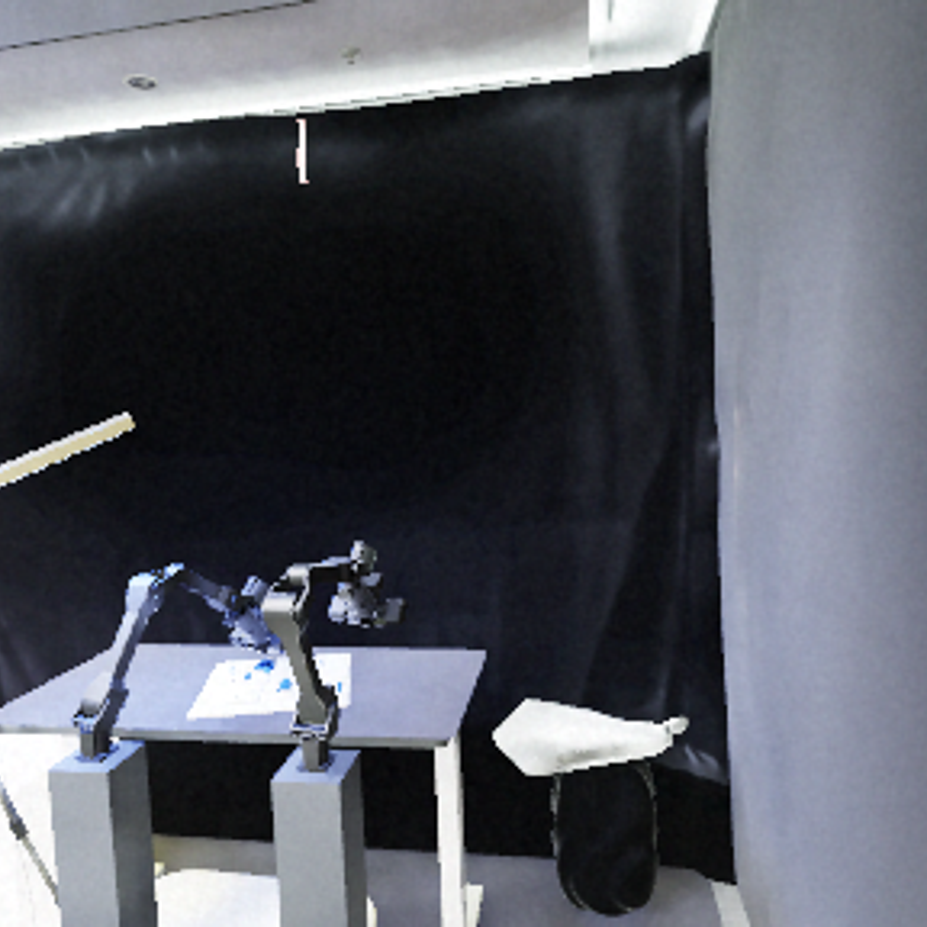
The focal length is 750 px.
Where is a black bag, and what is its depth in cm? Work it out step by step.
Position in the image: (587, 803)
Opposite edges: (553, 841), (656, 835)
Span in the image = sqrt((656 - 553)^2 + (841 - 835)^2) = 103 px
Real span ≈ 29.2 cm
Distance = focal length * real span / span in the image = 750 * 29.2 / 103 = 212.6 cm
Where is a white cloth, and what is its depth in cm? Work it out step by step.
Position in the image: (535, 722)
Opposite edges: (496, 738), (671, 738)
Span in the image = 671 - 496 = 175 px
Real span ≈ 48.6 cm
Distance = focal length * real span / span in the image = 750 * 48.6 / 175 = 208.3 cm
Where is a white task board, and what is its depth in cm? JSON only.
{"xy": [226, 700], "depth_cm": 187.4}
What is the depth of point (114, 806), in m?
1.57
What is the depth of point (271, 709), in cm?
182.3
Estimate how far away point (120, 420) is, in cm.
180.0
